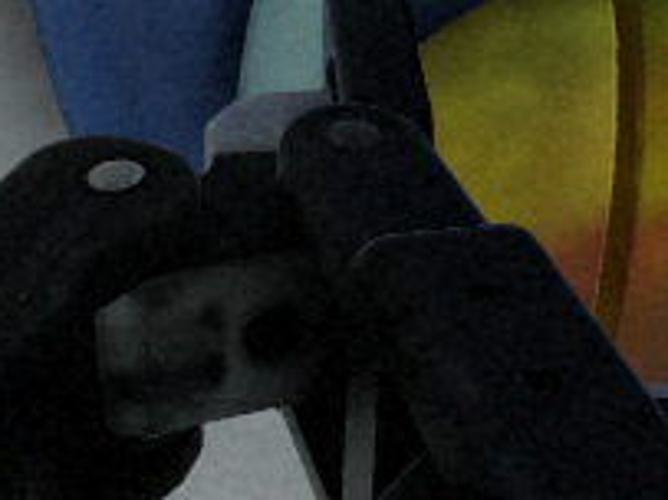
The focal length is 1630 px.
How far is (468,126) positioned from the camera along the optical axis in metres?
0.240

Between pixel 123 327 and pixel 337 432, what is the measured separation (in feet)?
0.068

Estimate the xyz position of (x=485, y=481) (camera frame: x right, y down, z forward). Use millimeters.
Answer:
(8, 12, 86)

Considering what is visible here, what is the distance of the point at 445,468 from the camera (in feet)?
0.302

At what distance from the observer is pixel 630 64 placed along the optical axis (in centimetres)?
24.0

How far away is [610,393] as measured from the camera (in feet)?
0.299

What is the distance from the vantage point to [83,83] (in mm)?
240

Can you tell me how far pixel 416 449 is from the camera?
0.355 feet

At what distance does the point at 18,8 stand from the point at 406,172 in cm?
14.5

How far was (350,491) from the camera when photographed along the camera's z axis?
11.6 centimetres

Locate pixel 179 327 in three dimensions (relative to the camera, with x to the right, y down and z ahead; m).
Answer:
(-0.012, 0.006, 0.123)

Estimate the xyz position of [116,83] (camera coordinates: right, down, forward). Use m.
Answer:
(-0.034, -0.026, 0.250)

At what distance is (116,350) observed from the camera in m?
0.122

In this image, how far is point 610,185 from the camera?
9.25 inches

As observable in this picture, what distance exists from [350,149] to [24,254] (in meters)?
0.027
